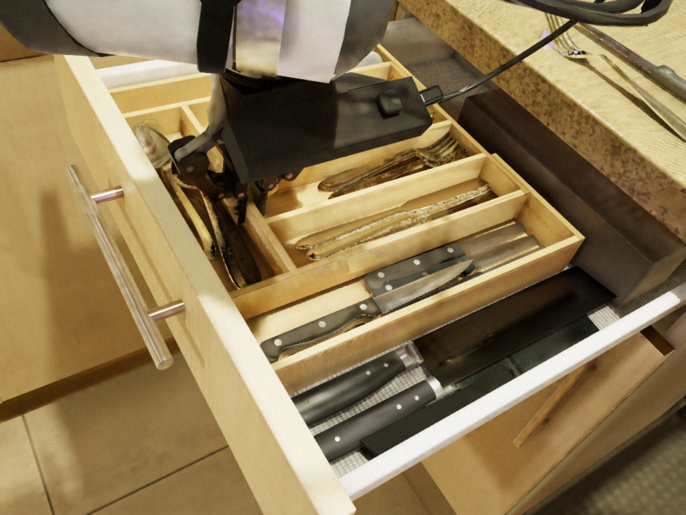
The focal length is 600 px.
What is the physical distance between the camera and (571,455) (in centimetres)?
80.3

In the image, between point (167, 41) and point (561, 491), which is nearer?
point (167, 41)

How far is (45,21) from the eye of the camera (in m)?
0.24

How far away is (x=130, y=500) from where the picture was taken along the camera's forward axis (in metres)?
1.07

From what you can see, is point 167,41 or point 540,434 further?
point 540,434

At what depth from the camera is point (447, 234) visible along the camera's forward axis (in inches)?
22.16

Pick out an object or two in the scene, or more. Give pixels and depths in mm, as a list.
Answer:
- steak knife (287,339): 474 mm
- teaspoon (193,216): 533 mm
- knives (413,206): 589 mm
- fork (678,127): 505 mm
- utensil (240,247): 517 mm

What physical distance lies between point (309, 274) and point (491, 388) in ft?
0.56

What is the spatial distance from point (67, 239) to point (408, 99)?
64.5cm

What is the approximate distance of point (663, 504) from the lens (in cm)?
121.4

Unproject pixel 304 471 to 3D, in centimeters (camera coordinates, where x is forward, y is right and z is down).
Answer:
(32.1, -2.1, 11.4)

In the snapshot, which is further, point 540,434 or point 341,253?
point 540,434

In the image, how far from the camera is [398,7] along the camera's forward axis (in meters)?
0.77

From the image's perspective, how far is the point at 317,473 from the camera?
321mm

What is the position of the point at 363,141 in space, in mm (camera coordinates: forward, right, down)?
(373, 13, -71)

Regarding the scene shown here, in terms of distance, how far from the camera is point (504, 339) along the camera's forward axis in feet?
1.68

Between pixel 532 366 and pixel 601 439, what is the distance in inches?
18.42

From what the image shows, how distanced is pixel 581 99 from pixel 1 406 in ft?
3.54
